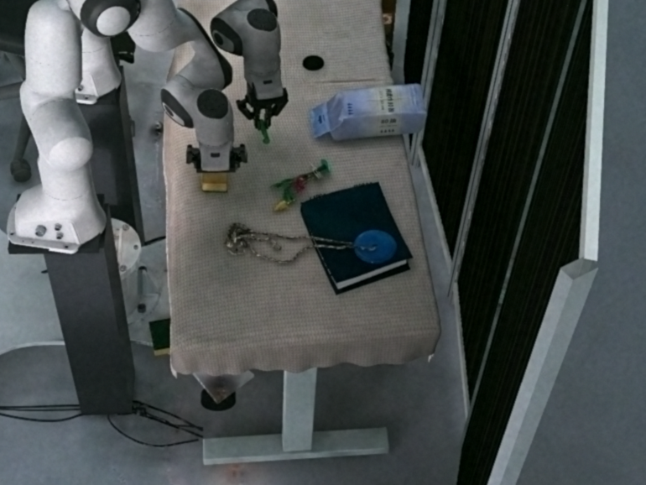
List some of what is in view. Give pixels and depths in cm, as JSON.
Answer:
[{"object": "light blue tissue pack", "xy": [390, 107], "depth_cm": 280.8}, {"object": "braided cord", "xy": [228, 242], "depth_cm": 258.1}, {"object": "blue disc", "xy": [378, 236], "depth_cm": 260.2}, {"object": "dark blue spiral notebook", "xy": [353, 212], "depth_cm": 266.8}]

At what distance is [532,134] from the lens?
235.5cm

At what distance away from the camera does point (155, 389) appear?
3209 millimetres

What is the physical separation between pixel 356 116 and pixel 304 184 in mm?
229

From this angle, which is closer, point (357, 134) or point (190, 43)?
point (190, 43)

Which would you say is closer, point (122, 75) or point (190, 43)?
point (190, 43)

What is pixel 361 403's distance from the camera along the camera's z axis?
10.521 feet

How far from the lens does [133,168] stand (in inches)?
127.37

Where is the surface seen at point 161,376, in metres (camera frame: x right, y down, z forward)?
(-0.472, 0.392, 3.239)

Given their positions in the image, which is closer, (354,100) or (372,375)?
(354,100)

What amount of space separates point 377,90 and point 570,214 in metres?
1.337

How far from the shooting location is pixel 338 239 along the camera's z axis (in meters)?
2.610

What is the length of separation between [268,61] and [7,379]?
1.308 m

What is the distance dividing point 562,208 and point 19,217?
135.5 centimetres

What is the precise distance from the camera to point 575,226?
1.506 metres

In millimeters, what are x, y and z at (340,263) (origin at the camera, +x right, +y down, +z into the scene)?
(41, 50, 2554)

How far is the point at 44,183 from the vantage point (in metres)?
2.453

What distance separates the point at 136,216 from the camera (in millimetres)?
3297
